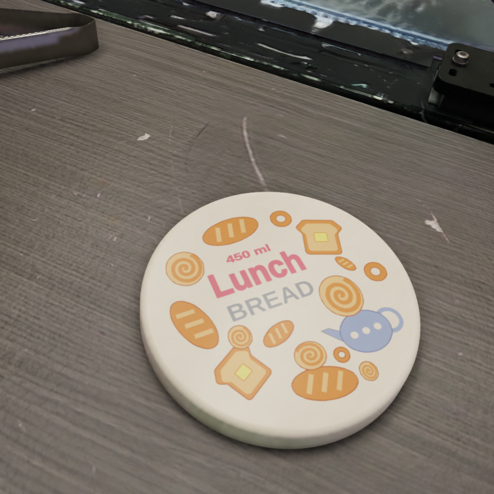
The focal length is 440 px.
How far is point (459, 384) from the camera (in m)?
0.20
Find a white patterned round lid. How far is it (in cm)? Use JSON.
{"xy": [263, 309], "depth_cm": 20.4}
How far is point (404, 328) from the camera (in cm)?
20.4
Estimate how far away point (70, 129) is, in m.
0.29
